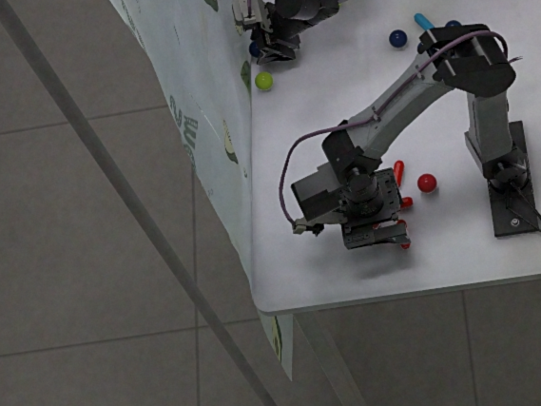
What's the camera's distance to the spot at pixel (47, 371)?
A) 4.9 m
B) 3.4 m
B
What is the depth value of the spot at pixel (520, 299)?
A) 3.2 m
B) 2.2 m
A
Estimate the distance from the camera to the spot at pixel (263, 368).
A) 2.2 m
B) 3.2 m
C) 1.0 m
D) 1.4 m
B
